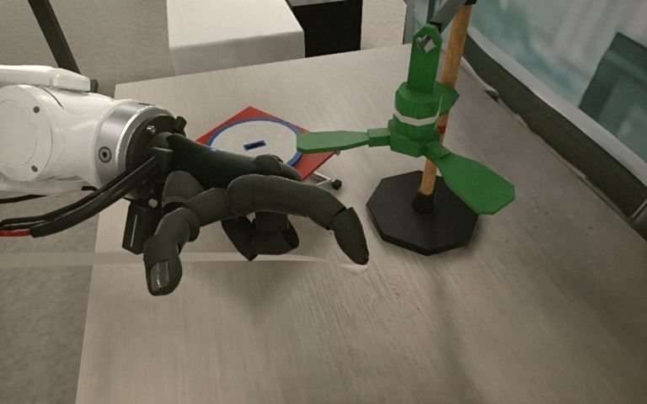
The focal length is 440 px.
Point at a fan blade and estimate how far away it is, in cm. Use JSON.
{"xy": [489, 189], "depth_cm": 33.9}
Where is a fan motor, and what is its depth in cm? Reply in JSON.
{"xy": [407, 121], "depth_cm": 36.3}
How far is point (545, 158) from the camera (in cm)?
70.1
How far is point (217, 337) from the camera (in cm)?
48.2
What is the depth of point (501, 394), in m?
0.433
